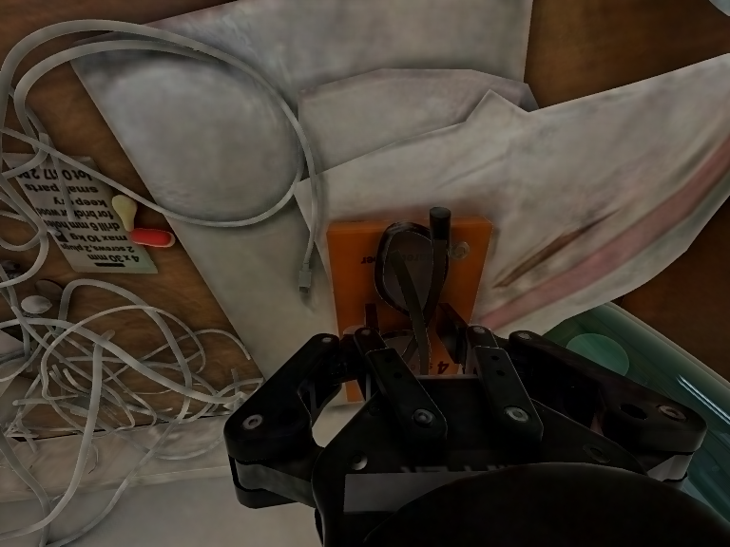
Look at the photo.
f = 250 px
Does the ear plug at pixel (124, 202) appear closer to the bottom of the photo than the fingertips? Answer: no
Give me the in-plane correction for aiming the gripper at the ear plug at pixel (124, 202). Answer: left by 17.4 cm; up by 7.3 cm
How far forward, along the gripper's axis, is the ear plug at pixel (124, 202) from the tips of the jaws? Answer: 0.7 cm
